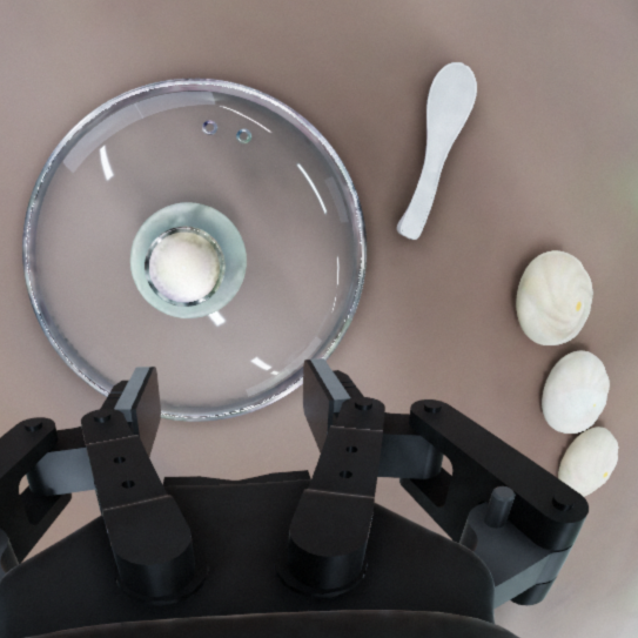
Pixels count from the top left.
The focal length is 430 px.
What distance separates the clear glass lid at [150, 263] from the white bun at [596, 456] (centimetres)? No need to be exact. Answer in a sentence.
It's about 46 centimetres.
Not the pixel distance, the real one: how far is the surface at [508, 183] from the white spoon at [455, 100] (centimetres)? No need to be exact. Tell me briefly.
About 8 centimetres, straight-line.
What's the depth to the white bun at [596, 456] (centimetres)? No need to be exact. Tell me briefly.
Roughly 39 centimetres from the viewpoint.
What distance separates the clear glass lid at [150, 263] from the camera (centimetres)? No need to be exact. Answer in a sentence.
That's 21 centimetres.
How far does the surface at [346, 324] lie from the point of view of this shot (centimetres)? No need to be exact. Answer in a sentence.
It's 31 centimetres away.
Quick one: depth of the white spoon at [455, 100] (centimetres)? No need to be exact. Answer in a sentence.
It's about 29 centimetres away.
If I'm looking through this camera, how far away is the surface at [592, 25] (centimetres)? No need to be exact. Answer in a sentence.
The surface at [592, 25] sits about 32 centimetres away.
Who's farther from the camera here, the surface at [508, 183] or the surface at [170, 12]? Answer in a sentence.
The surface at [508, 183] is farther.
